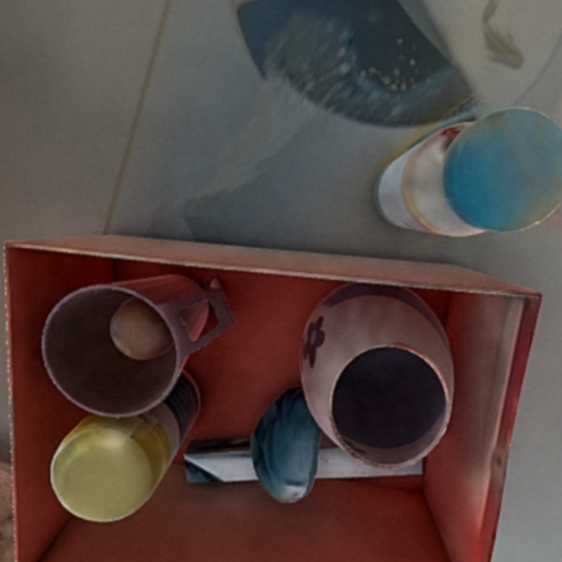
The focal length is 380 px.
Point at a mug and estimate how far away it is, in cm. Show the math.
Pixel: (80, 313)
Edges: (44, 360), (217, 336)
Size in pixels = sqrt((217 - 44)**2 + (360 - 336)**2) = 175 px
Real size ~ 9.5 cm
Distance = focal length * real size / size in pixels = 380 * 9.5 / 175 = 20.6 cm
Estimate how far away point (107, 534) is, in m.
0.264
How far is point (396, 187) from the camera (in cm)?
21.0
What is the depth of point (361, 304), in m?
0.232
